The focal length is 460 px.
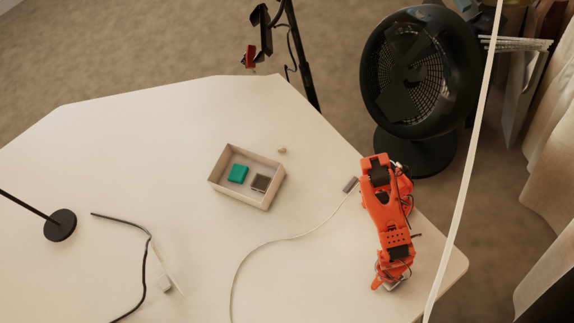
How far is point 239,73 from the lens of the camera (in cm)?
233.8

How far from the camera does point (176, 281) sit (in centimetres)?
105.7

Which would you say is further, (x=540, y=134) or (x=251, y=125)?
(x=540, y=134)

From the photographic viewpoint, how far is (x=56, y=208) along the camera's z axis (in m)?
1.234

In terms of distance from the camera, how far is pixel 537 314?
1.524 meters

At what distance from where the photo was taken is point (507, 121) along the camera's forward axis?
68.82 inches

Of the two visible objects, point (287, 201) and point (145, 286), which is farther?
point (287, 201)

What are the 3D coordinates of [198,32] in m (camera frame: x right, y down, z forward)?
(-0.496, -0.721, 2.555)

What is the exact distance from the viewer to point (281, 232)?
1.058 metres

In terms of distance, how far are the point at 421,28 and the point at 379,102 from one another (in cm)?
26.2

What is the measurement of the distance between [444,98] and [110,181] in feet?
3.234

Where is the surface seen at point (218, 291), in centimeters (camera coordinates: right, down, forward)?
(-15.2, 29.1, 102.3)

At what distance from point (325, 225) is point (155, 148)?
53.3cm

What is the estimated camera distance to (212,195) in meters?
1.147

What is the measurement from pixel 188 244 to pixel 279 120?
0.394 metres

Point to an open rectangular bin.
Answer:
(227,164)

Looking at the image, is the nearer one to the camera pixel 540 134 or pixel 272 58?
pixel 540 134

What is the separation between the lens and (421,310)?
2.992ft
